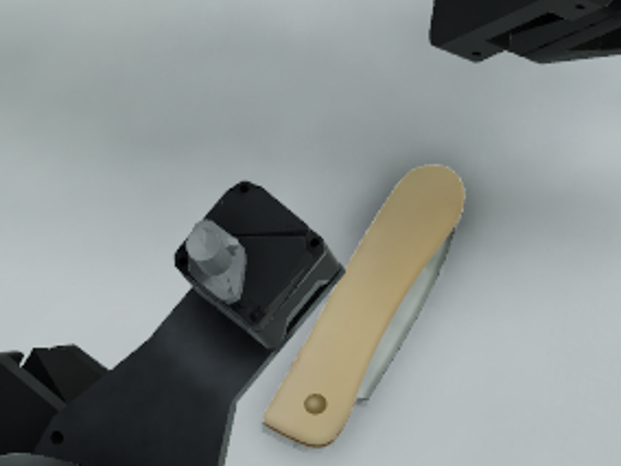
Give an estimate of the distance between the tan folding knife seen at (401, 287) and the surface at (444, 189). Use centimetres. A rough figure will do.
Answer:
Best guess: 4 centimeters.
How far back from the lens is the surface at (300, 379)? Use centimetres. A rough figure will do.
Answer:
Around 86 centimeters.
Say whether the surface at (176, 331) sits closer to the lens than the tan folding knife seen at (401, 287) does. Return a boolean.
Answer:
true
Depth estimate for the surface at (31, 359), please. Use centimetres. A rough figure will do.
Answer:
The surface at (31, 359) sits about 69 centimeters away.
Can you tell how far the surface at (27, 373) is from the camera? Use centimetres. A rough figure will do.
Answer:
Estimated at 68 centimeters.
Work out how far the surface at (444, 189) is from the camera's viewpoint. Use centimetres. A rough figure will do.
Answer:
89 centimeters from the camera.
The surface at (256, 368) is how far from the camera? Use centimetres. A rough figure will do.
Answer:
Estimated at 64 centimeters.
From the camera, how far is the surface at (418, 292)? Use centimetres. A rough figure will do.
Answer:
Looks like 88 centimeters.
